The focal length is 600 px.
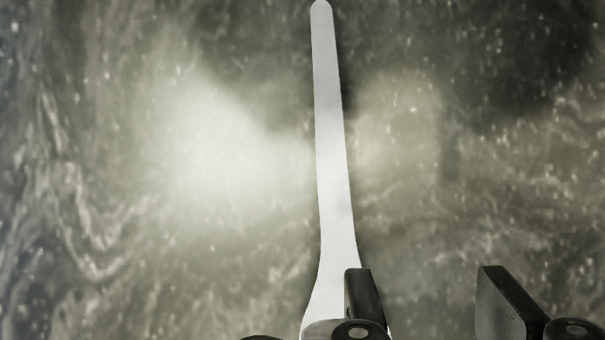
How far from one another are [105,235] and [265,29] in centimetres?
9.2

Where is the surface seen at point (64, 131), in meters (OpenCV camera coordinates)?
(-0.082, -0.013, 0.207)

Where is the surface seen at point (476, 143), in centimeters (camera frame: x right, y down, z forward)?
(6.3, -0.9, 21.6)

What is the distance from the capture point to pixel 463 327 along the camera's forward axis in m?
0.222

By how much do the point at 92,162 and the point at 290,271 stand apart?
79 millimetres

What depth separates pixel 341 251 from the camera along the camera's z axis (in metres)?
0.209

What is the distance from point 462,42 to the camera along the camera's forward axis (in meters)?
0.212

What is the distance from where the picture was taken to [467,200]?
21.7 centimetres

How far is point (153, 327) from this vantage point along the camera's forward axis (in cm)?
21.6

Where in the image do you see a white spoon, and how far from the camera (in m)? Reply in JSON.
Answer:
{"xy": [331, 298], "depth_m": 0.213}

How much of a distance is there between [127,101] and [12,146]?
42 millimetres

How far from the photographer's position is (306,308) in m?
0.218

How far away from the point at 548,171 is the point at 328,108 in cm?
8.4

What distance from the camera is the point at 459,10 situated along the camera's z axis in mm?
210

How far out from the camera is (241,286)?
0.709ft
